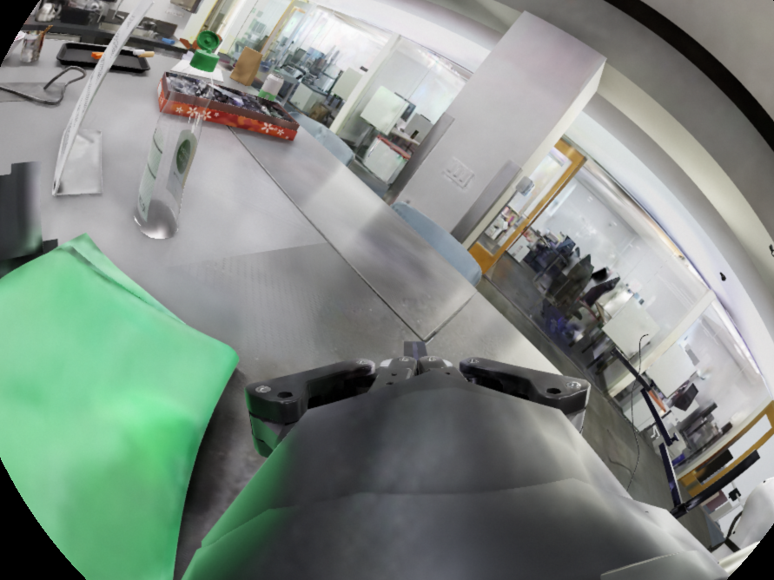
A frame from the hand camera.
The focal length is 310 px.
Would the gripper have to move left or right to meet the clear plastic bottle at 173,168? Left
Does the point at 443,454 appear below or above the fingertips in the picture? Below
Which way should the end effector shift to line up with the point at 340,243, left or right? Left
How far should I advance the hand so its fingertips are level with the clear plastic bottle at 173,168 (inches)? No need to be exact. ~3 in
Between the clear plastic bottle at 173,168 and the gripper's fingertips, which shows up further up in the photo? The clear plastic bottle at 173,168
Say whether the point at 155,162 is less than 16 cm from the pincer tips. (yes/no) No
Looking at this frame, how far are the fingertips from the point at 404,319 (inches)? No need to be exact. ~13 in
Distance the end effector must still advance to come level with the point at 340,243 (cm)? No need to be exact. ~38 cm
